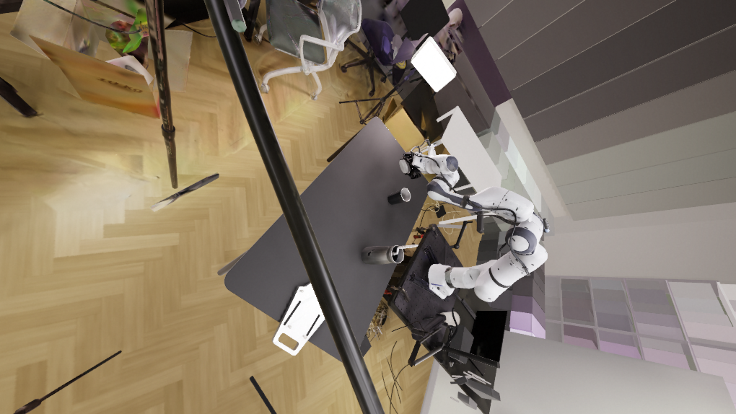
**Question:** How far does the silver steel flask at (379,254) lie from the point of view of this shot?
**Answer:** Estimated at 102.2 cm.

**Question:** Find the depth of the white slab at (299,327).
**Answer:** The white slab at (299,327) sits about 85.7 cm away.

**Question:** How far from the camera would you say point (423,247) is?
**Answer:** The depth is 138.5 cm.

**Question:** Determine whether point (322,224) is located at a distance greater than 50 cm from the camera.
**Answer:** yes

**Question:** Depth to point (408,177), please.
**Answer:** Looks like 152.4 cm.

**Question:** What's the as-the-crow-flies distance from the white slab at (299,327) to the silver steel flask at (379,254)?
**Answer:** Estimated: 45.1 cm.

